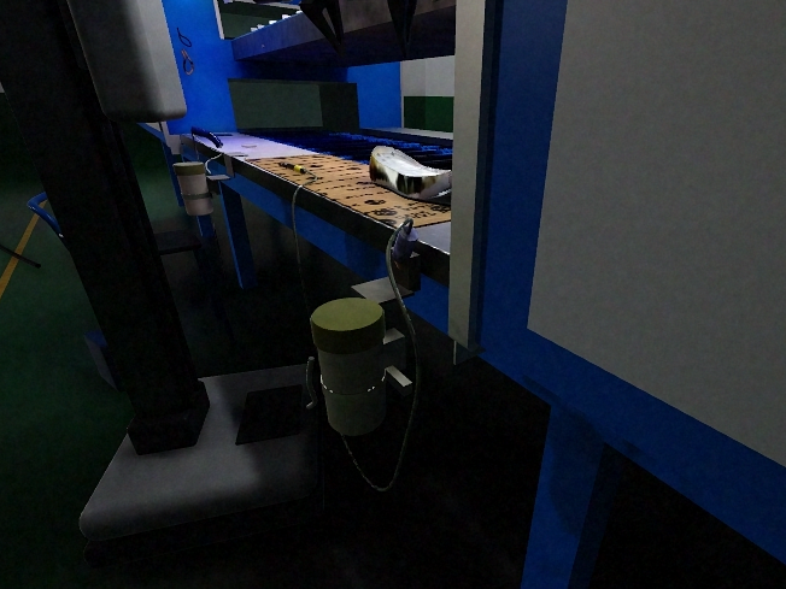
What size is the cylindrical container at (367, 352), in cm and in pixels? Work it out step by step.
Actual size ~ 15.0 cm
Opposite edges: (351, 297), (375, 428)
Size in pixels = sqrt((375 - 351)**2 + (428 - 297)**2) = 133 px
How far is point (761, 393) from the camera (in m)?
0.182
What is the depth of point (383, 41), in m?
1.190
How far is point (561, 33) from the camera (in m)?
0.225
